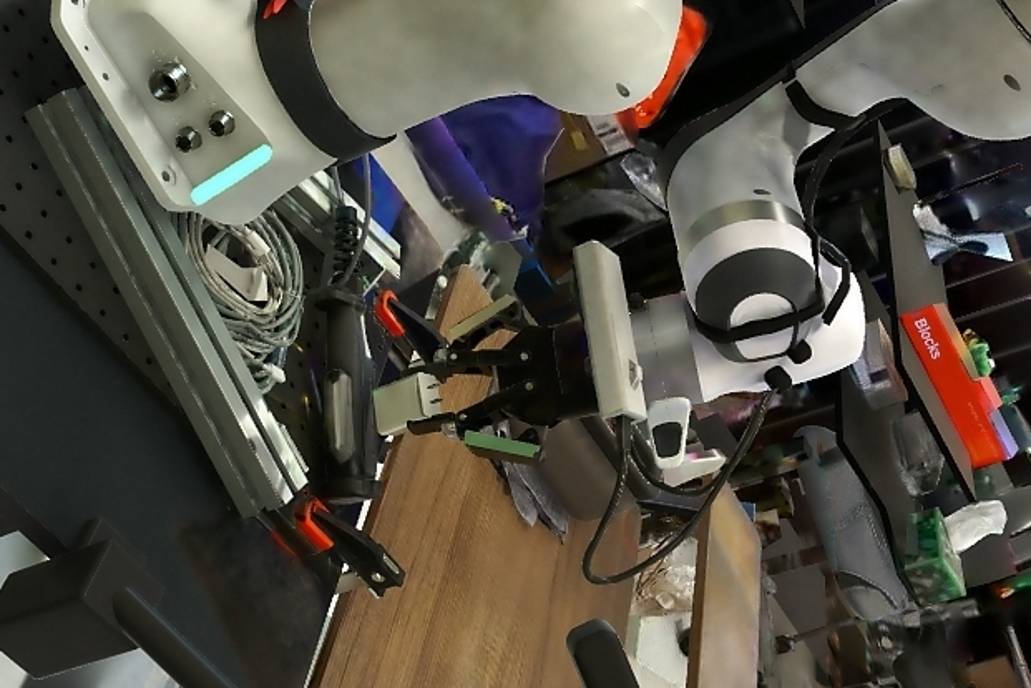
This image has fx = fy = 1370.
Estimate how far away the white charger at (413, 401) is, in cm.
110.4
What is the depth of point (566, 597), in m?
1.530
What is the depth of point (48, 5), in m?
1.023
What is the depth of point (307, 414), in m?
1.129
